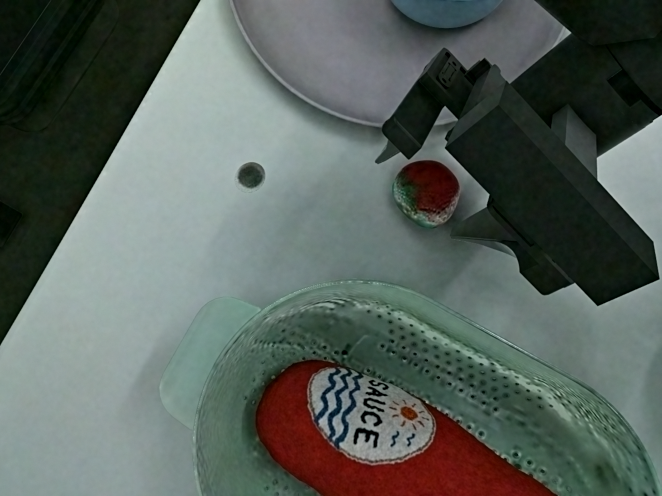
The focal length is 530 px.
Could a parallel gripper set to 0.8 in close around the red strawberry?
No.
